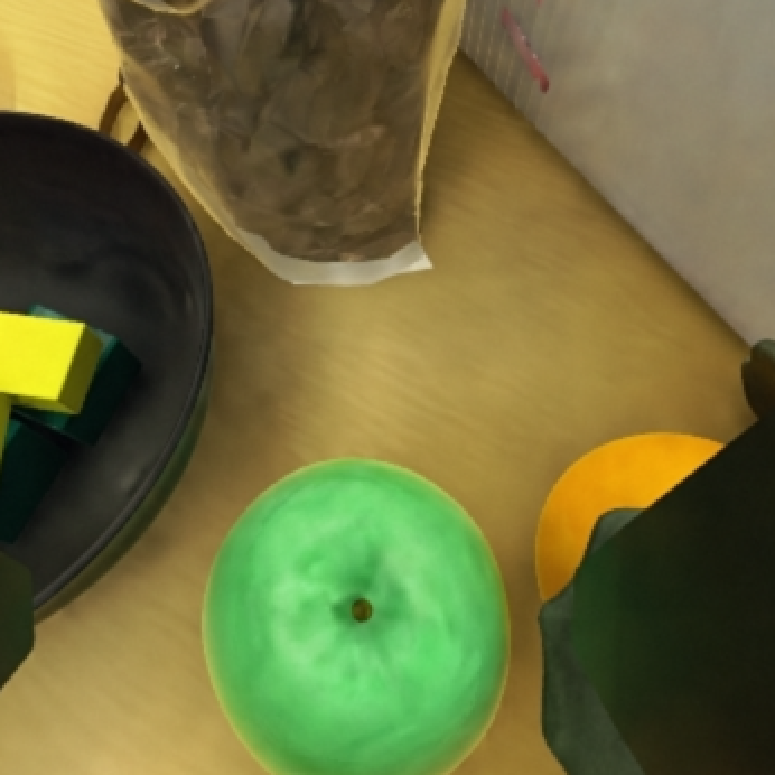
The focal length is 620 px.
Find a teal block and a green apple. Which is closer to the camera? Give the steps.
Teal block: at (104, 379), depth: about 20.6 cm
Green apple: at (386, 576), depth: about 13.4 cm
Compare the depths: 13.4 < 20.6
Answer: green apple
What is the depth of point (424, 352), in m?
0.240
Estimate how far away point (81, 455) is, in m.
0.214
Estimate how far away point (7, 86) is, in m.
0.312
